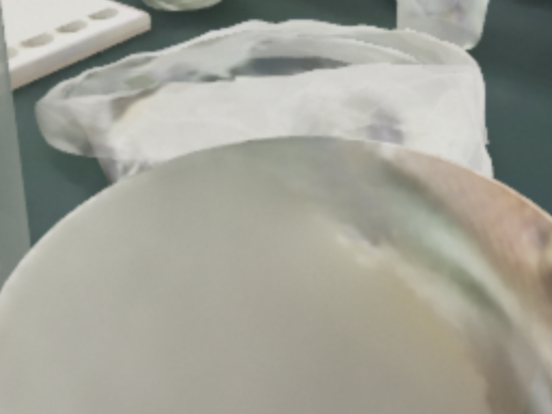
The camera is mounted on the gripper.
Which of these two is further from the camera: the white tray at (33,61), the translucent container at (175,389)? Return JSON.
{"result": "white tray"}

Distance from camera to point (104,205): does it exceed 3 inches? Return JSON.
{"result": true}

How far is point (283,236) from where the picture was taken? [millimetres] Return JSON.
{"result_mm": 143}

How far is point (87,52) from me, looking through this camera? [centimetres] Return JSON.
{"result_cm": 46.4}

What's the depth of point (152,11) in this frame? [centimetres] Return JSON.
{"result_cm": 52.7}

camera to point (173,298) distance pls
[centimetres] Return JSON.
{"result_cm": 14.1}

